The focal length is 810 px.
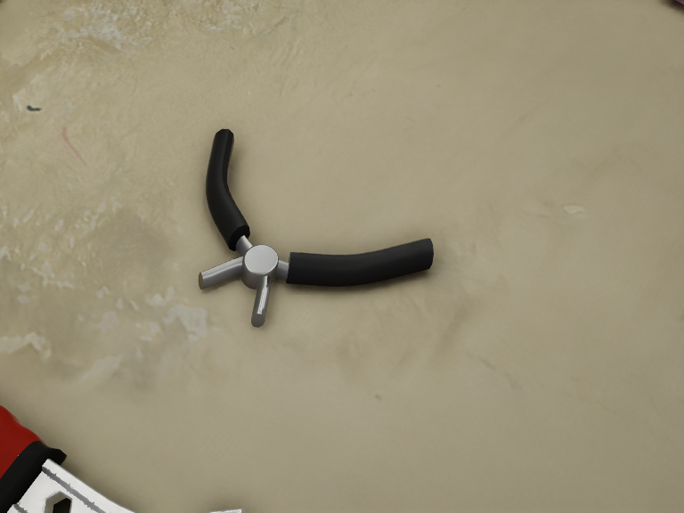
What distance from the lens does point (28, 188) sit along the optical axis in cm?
36.5

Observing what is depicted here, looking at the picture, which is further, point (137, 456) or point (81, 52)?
point (81, 52)

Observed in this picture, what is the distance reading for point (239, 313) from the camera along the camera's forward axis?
32.9 cm

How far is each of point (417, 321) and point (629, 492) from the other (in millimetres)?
99

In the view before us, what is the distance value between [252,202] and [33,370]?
11.6 cm

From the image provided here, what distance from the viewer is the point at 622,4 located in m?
0.431

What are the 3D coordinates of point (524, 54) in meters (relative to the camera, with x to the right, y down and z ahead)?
(0.092, -0.102, 0.411)

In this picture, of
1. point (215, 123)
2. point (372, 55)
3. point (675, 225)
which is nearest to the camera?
point (675, 225)

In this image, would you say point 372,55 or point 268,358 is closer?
point 268,358

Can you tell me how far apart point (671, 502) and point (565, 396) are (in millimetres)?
51

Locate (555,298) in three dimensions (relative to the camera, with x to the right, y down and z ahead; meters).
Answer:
(0.087, 0.017, 0.332)

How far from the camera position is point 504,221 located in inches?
13.91

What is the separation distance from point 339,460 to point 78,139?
0.200m

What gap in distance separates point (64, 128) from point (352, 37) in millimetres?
152

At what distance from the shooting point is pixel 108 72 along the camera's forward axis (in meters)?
0.406

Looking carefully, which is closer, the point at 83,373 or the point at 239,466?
the point at 239,466

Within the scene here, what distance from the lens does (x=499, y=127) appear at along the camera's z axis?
383 mm

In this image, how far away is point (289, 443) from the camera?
0.298 m

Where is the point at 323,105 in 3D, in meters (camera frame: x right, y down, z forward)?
(-0.009, -0.073, 0.392)

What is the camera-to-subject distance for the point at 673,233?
34.9 cm

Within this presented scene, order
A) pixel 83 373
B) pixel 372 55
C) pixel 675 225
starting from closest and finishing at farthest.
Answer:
pixel 83 373, pixel 675 225, pixel 372 55

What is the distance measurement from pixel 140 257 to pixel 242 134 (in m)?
0.080

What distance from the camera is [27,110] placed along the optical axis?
1.286 feet
